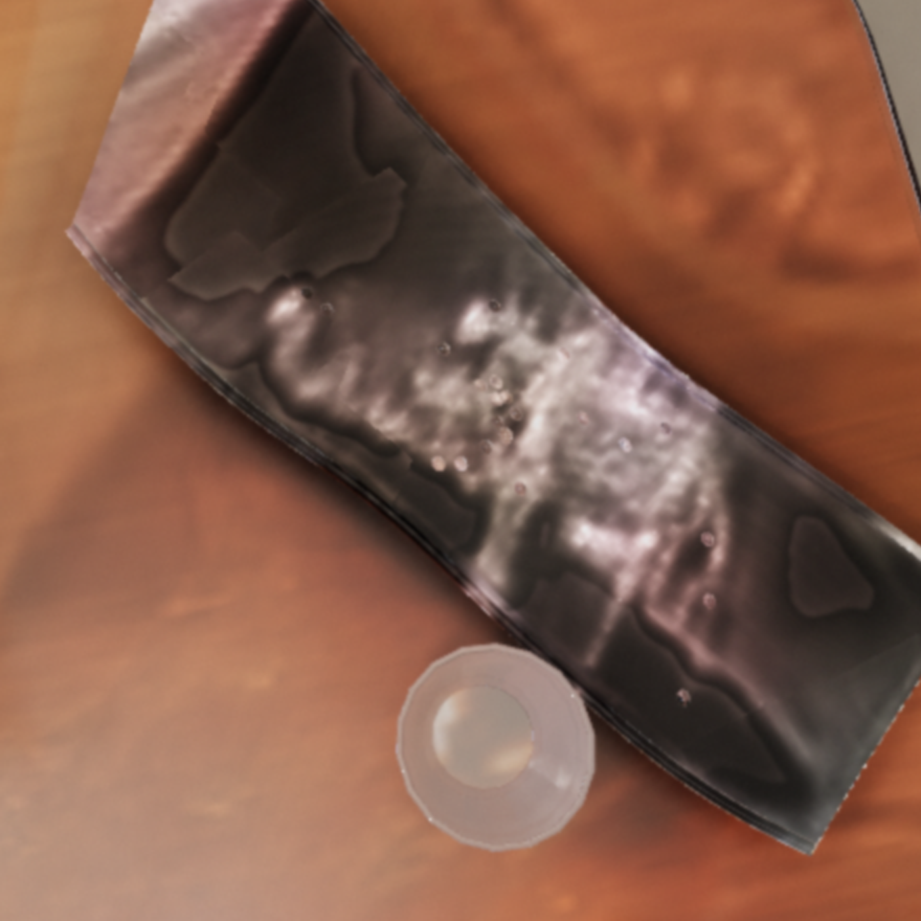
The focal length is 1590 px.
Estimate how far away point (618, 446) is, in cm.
48.3
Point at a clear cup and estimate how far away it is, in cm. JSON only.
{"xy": [467, 762], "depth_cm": 46.6}
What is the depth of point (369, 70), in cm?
50.1
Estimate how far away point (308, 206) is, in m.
0.49
